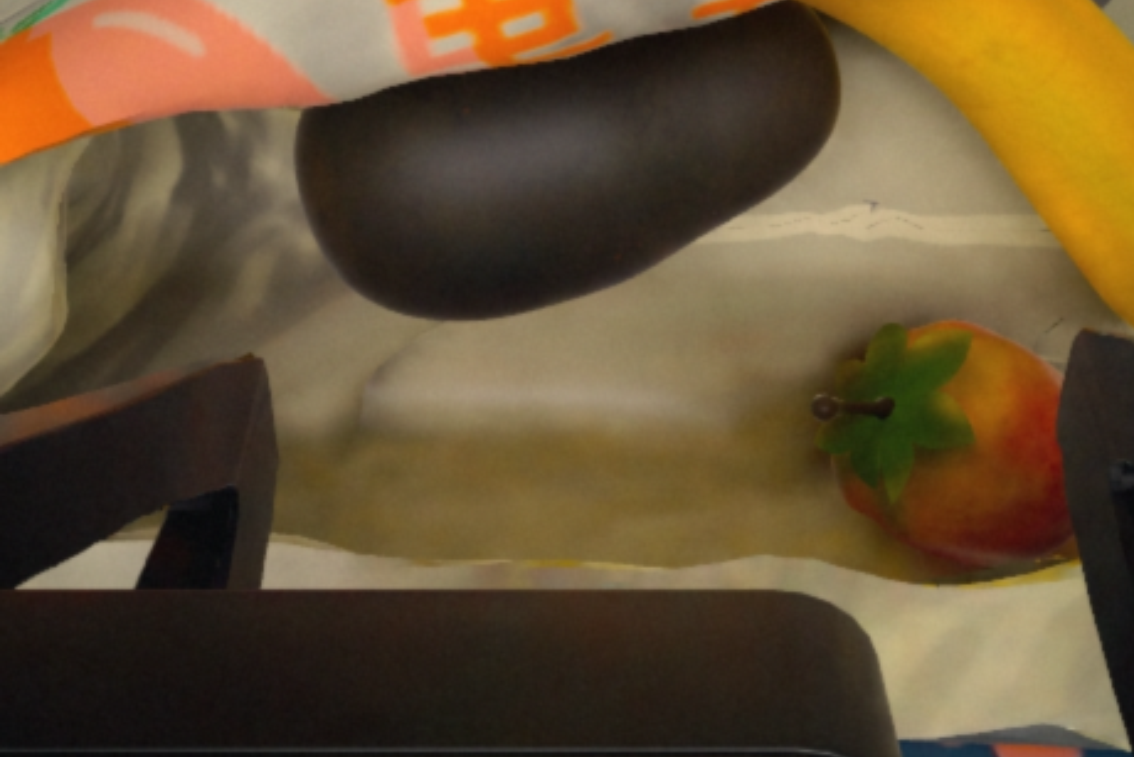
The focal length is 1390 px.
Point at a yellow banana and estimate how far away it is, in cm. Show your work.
Location: (1085, 75)
Edge pixels: (1004, 167), (1128, 40)
Apparent span = sqrt((1128 - 1004)^2 + (167 - 40)^2) = 177 px
Actual span: about 2.9 cm
Depth = focal length * actual span / apparent span = 1390 * 2.9 / 177 = 22.8 cm
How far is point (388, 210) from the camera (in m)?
0.208
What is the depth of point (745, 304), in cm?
30.0
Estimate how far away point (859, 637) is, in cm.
6.3
